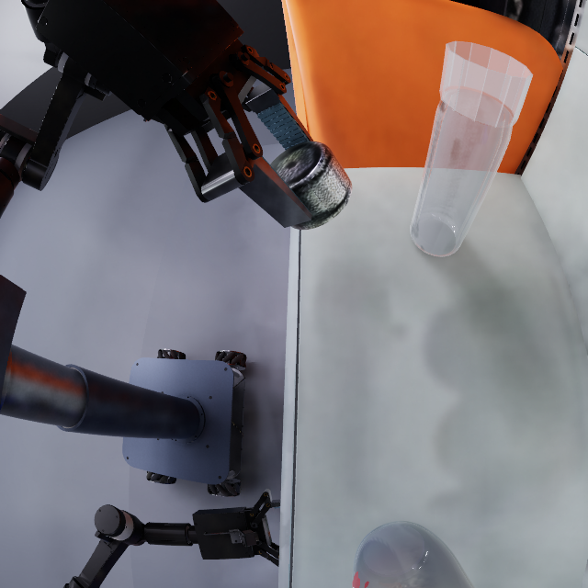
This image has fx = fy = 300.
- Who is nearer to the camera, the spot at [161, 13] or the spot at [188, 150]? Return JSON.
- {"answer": "spot at [161, 13]"}
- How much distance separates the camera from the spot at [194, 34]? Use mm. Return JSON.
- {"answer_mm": 109}
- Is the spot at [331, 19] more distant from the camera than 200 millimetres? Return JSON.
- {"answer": true}
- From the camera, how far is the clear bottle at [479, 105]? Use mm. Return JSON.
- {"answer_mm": 125}
